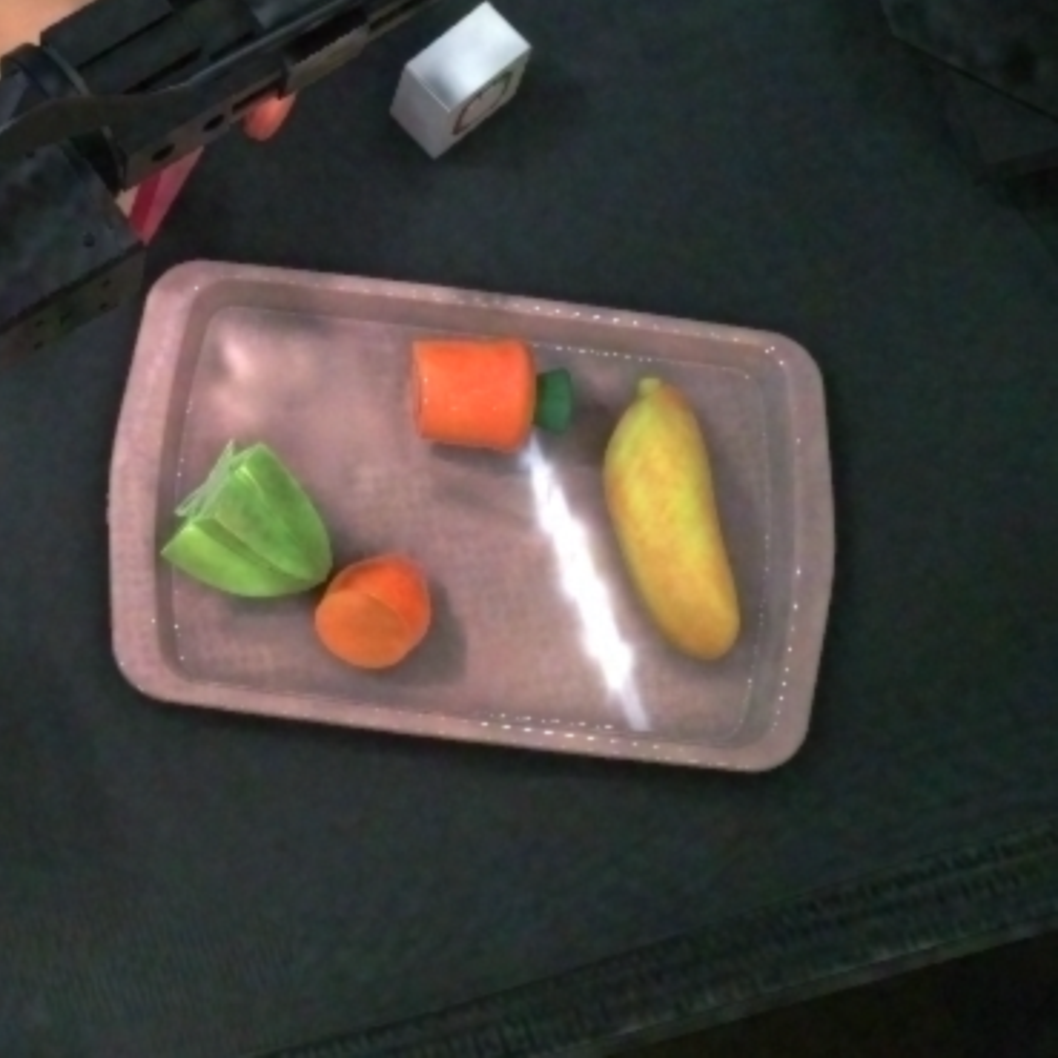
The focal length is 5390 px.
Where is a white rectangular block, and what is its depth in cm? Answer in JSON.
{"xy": [440, 116], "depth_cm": 170.9}
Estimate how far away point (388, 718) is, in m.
1.648
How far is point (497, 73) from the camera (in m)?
1.707
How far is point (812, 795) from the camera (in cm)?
166.8
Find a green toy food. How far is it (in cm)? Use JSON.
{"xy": [227, 529], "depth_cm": 163.1}
